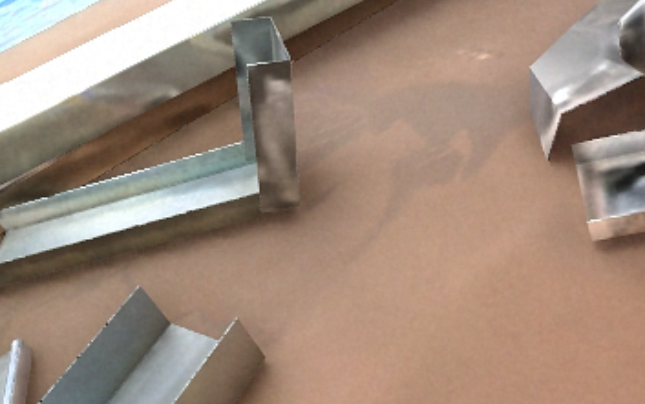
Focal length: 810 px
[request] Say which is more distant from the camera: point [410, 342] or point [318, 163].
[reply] Point [318, 163]
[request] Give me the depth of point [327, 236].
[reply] Approx. 28.0 centimetres
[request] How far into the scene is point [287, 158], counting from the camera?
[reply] Approx. 27.9 centimetres
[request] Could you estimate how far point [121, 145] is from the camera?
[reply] Approx. 35.5 centimetres
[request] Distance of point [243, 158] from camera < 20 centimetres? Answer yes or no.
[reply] No
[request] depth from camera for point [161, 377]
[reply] Approx. 26.1 centimetres
